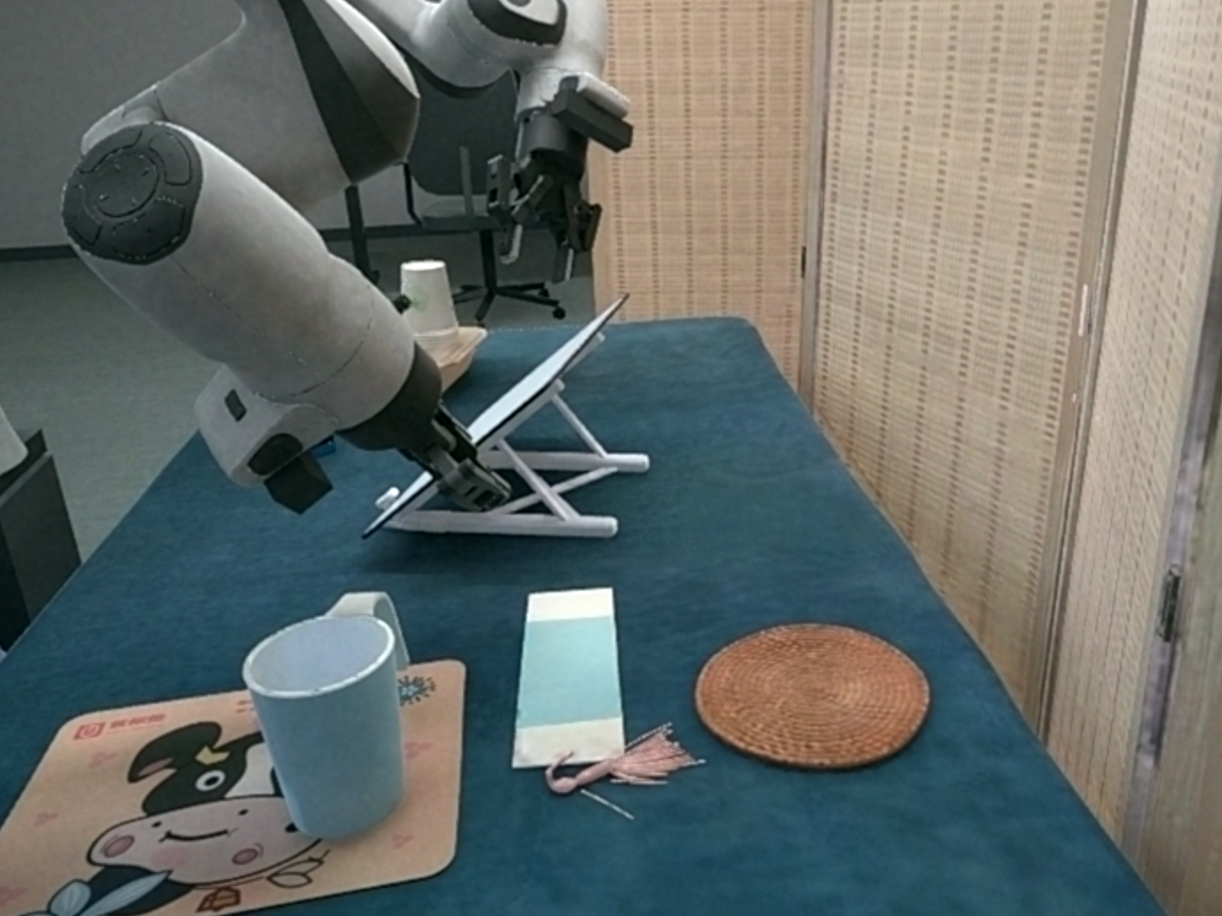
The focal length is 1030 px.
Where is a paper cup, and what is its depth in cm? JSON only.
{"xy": [430, 313], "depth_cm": 126.7}
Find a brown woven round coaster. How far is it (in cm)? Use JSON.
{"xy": [801, 701], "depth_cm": 67.2}
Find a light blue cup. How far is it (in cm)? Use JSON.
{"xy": [345, 701], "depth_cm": 53.7}
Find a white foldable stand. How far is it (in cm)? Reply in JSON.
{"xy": [467, 524], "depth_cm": 91.3}
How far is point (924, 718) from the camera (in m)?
0.656
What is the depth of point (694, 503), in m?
0.967
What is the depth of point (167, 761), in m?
0.635
